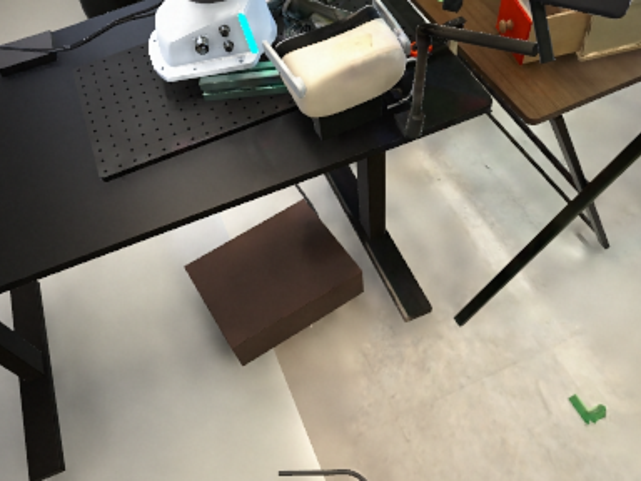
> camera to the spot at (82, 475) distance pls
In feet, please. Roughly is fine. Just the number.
5
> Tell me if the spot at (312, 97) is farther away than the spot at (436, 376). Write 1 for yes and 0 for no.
0
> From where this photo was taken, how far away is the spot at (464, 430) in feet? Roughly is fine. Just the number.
5
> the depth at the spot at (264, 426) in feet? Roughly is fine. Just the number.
5
